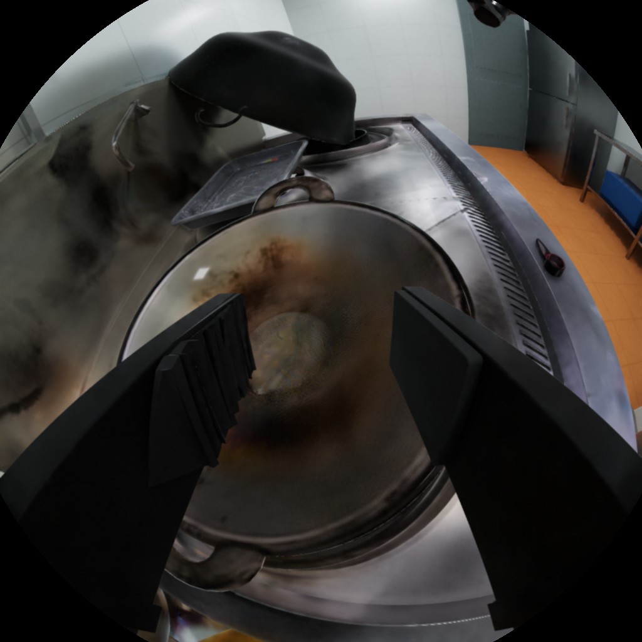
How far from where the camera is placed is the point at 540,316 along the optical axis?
0.227 m

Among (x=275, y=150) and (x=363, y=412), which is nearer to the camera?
(x=363, y=412)

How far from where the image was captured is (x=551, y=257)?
0.698ft

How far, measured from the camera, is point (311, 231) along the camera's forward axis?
11.30 inches

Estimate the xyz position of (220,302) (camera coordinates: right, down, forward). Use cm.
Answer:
(-2.8, -0.5, 6.7)

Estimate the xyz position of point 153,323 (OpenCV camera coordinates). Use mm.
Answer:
(-196, 3, 248)

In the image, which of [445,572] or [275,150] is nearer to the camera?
[445,572]

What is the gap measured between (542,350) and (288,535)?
0.297 m

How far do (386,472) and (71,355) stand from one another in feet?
1.553

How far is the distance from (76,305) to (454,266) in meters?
0.527

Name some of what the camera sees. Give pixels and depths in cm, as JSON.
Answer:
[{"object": "curved metal faucet", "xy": [139, 113], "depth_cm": 30.3}, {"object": "large black cookware", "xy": [288, 78], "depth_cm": 38.9}, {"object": "grey metal tray", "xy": [221, 205], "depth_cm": 48.0}]

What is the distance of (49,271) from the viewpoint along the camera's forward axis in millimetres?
222

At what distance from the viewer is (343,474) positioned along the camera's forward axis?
139mm

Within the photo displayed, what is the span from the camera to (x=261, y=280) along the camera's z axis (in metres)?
0.299

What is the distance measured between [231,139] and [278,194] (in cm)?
68.9

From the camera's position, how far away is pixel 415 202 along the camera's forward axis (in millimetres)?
408

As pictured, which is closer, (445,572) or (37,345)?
(445,572)

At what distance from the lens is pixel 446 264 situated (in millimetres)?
179
